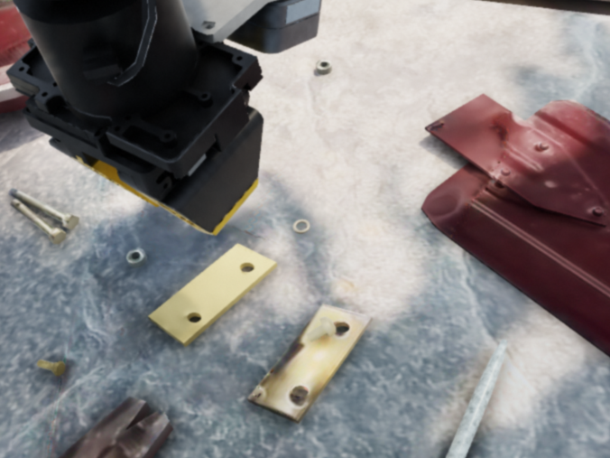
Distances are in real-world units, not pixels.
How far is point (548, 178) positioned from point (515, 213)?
0.097 feet

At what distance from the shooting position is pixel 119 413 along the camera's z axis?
1.242 ft

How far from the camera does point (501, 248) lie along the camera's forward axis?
0.418 m

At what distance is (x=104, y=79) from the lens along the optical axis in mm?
274

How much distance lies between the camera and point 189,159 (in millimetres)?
288

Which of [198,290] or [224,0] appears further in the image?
[198,290]

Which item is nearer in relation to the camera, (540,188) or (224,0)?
(224,0)

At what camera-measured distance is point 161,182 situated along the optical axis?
308 millimetres

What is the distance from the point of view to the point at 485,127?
46.6 cm

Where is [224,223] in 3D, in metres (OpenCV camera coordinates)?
(-0.036, -0.002, 0.354)

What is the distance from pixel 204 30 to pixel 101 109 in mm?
53

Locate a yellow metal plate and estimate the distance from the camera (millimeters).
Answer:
[172,316], 414 millimeters

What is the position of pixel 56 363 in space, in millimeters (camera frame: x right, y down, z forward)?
(-127, 69, 402)

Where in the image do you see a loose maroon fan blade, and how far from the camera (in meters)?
(567,232), 0.419 meters

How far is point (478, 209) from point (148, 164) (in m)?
0.204

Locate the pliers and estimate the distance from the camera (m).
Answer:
[125, 456], 0.364 m

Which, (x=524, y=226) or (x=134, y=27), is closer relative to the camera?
(x=134, y=27)

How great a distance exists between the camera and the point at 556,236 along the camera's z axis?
0.418 metres

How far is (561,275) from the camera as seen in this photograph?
1.321 feet
